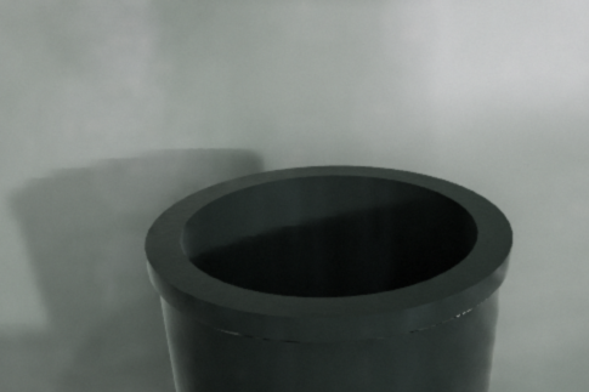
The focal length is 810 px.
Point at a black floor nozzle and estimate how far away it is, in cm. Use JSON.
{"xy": [273, 336], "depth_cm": 7.3}
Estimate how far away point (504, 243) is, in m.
0.09
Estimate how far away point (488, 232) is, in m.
0.09
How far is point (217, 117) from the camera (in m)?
0.14
